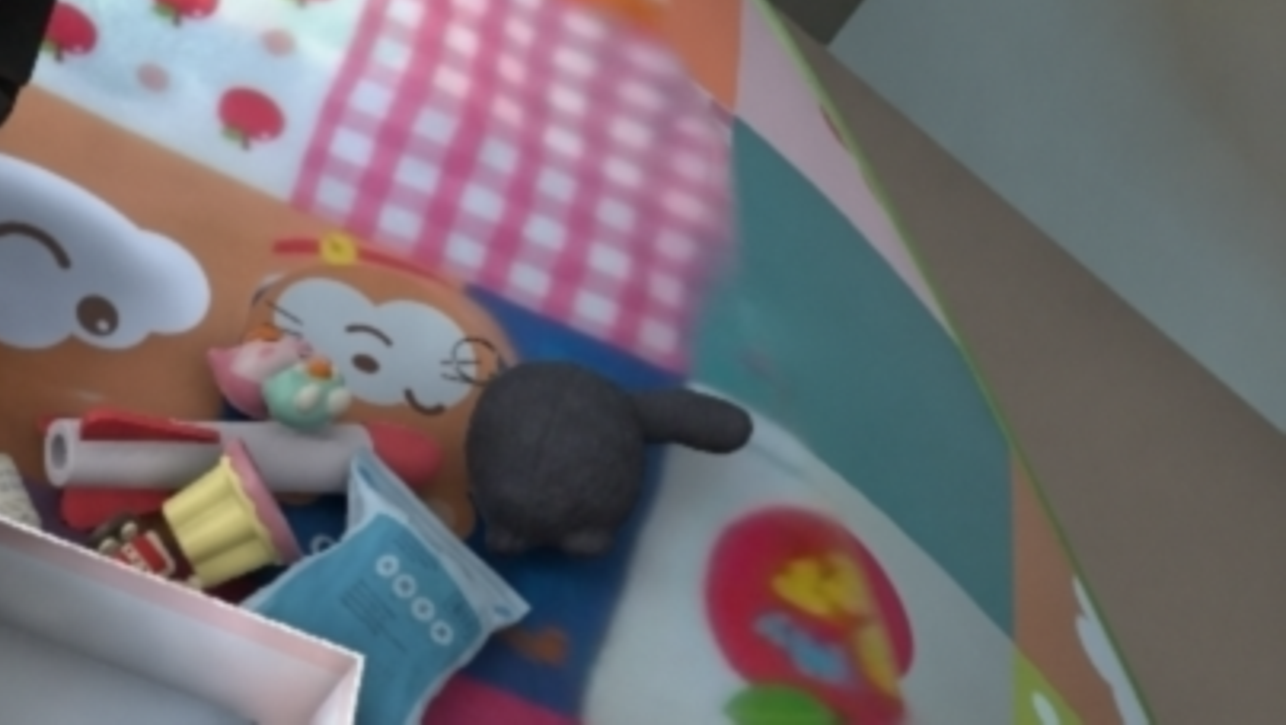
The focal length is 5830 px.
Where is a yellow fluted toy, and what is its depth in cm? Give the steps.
Location: (209, 525)
Endpoints: (193, 482), (244, 574)
Apparent size = sqrt((244 - 193)**2 + (574 - 482)**2) = 105 px
Actual size ~ 4.3 cm
Distance = focal length * actual size / apparent size = 5830 * 4.3 / 105 = 238.8 cm
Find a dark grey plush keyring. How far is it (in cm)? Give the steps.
Location: (563, 442)
Endpoints: (563, 549), (605, 377)
Apparent size = sqrt((605 - 563)**2 + (549 - 377)**2) = 177 px
Actual size ~ 7.4 cm
Distance = focal length * actual size / apparent size = 5830 * 7.4 / 177 = 243.7 cm
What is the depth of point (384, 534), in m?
2.379
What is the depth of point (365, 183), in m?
2.551
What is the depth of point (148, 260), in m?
2.485
